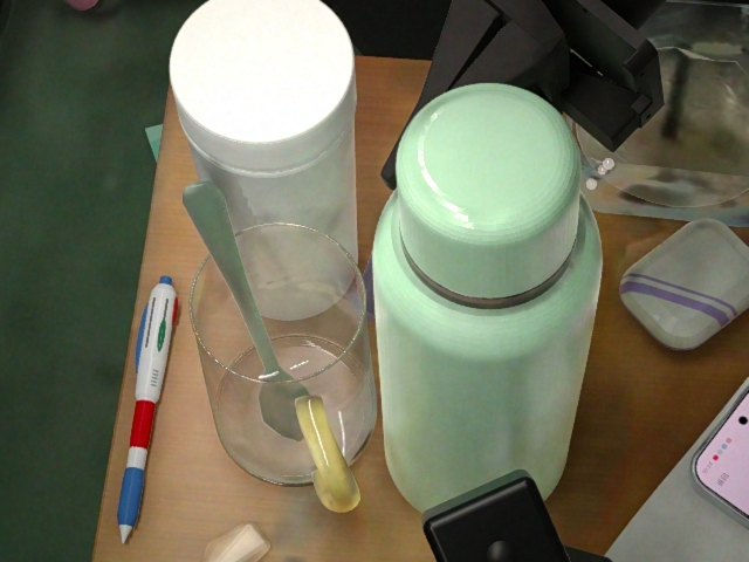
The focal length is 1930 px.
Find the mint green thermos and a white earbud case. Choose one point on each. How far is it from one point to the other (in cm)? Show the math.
Mint green thermos: pixel (490, 412), depth ≈ 71.6 cm
White earbud case: pixel (713, 259), depth ≈ 86.7 cm
Offset across the image ≈ 12.4 cm
Depth offset = 86.7 - 71.6 = 15.1 cm
Straight-line distance = √(offset across the image² + depth offset²) = √(12.4² + 15.1²) = 19.5 cm
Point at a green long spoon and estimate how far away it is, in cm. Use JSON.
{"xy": [203, 214], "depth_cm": 74.4}
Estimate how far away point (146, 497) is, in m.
0.85
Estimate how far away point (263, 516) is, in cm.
84.3
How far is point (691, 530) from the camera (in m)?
0.83
